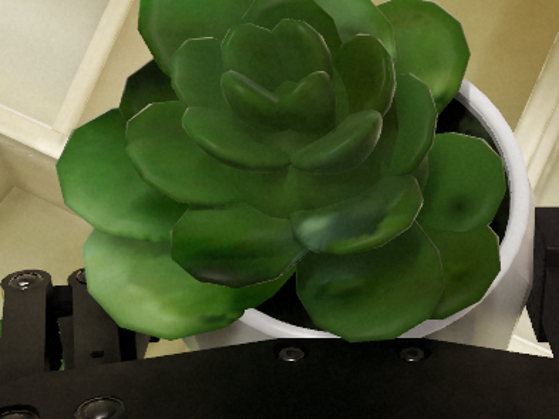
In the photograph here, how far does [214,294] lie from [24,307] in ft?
0.093

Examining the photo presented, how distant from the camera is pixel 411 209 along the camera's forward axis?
13.4cm

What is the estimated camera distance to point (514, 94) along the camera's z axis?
12.86 inches

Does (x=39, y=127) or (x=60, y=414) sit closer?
(x=60, y=414)

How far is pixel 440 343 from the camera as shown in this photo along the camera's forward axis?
0.137 m

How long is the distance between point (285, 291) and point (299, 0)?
0.044 metres

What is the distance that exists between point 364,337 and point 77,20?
26.5 centimetres

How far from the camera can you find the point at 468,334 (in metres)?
0.155

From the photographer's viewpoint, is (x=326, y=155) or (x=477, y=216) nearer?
(x=326, y=155)

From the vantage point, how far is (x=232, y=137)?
133 millimetres

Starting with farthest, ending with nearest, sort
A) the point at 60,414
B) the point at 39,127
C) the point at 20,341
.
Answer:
1. the point at 39,127
2. the point at 20,341
3. the point at 60,414

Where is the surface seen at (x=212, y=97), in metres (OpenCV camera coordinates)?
(-0.009, -0.015, 0.138)

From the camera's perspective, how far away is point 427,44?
16.5 centimetres

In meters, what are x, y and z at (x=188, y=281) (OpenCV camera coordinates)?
(-0.013, 0.011, 0.154)

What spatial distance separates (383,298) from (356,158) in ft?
0.068

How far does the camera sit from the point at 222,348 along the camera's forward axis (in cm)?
13.7

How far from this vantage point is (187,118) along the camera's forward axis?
13.2 cm
